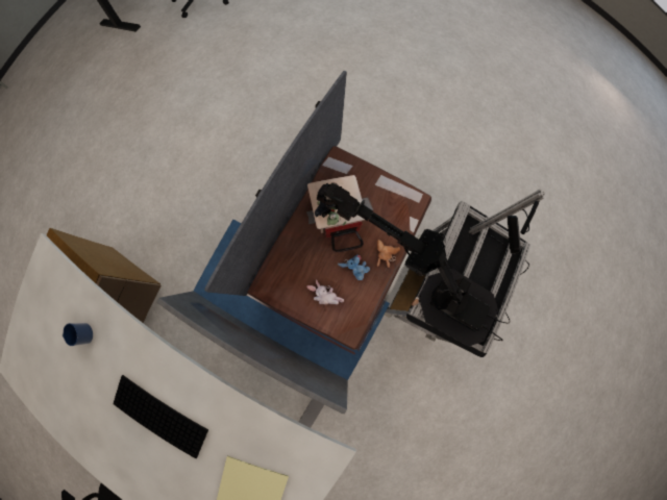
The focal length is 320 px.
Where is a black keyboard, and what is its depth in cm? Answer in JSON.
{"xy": [169, 427], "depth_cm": 85.1}
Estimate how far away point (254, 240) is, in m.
0.865
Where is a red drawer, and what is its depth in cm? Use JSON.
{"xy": [332, 233], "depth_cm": 100.1}
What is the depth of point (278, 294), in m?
1.013
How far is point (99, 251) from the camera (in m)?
1.389
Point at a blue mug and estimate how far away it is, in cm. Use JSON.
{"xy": [84, 333], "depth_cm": 85.5}
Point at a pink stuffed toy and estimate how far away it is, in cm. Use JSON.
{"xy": [330, 297], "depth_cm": 98.2}
